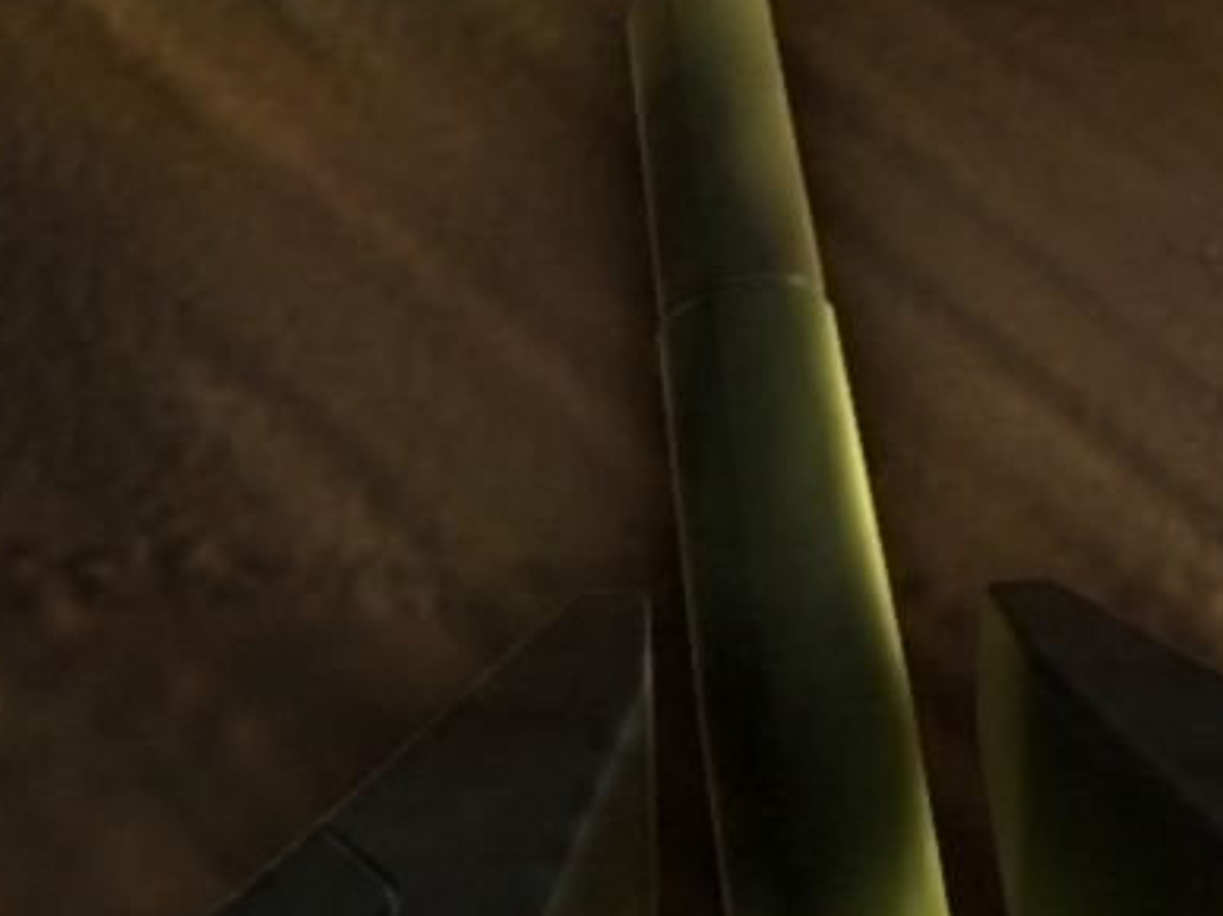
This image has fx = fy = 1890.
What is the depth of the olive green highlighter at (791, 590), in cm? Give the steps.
Real size: about 1.2 cm
Edges: (689, 607), (887, 576)
Size in pixels = sqrt((887 - 689)^2 + (607 - 576)^2) = 200 px
Distance = focal length * real size / size in pixels = 1890 * 1.2 / 200 = 11.3 cm
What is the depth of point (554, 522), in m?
0.127
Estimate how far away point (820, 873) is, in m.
0.106
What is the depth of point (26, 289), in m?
0.132
